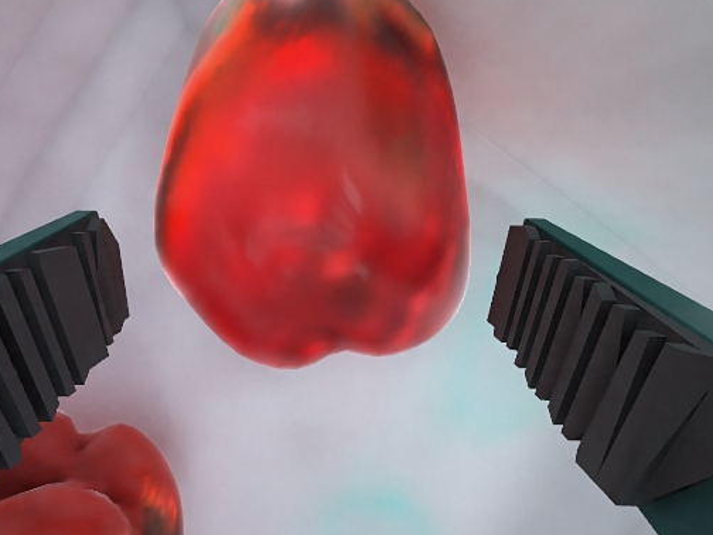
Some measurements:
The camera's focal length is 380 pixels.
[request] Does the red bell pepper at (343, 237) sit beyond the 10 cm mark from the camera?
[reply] no
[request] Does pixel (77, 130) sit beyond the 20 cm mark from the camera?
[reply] no
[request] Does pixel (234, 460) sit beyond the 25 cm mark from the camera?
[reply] no
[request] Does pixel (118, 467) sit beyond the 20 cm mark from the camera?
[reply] no
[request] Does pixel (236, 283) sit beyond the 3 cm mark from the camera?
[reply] yes
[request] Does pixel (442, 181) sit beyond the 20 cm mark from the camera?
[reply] no
